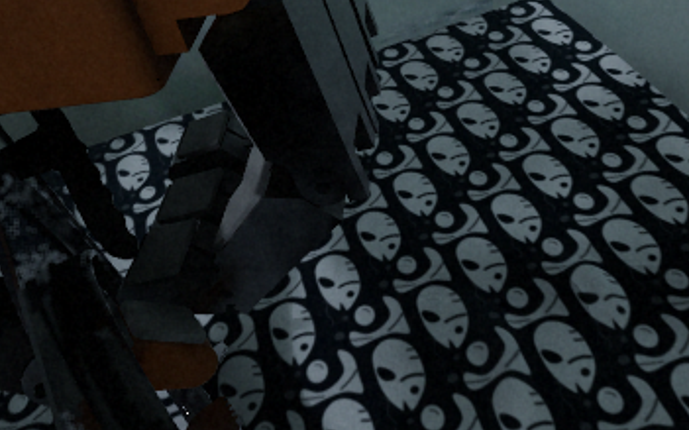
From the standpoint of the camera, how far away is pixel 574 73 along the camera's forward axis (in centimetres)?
48.2

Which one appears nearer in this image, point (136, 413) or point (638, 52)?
point (136, 413)

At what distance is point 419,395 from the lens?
0.334 meters

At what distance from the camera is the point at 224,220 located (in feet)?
0.735

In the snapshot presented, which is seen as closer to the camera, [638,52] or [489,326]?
[489,326]

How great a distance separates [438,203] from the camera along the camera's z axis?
1.392ft

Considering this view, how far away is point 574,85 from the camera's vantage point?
0.472 metres

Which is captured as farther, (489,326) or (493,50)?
(493,50)

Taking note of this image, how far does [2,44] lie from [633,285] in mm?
313

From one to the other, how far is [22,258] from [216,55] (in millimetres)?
94

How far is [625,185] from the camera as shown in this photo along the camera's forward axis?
393 millimetres

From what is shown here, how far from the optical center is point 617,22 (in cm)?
53.6

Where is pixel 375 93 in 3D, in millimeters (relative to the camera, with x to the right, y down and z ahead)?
(13, -46, 238)

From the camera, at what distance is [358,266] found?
40.5 cm

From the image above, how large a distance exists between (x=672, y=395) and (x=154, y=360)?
0.782 feet

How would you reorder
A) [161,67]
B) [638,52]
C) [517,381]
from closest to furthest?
[161,67]
[517,381]
[638,52]

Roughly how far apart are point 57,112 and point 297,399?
191 mm

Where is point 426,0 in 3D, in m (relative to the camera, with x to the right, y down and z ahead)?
(0.099, -0.253, 0.745)

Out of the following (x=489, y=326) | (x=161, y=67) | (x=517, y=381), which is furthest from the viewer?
(x=489, y=326)

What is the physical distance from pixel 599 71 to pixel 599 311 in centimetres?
22.3

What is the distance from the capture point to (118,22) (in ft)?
0.505

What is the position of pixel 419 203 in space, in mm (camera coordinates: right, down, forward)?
(52, -8, 429)

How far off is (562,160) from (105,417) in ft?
1.101
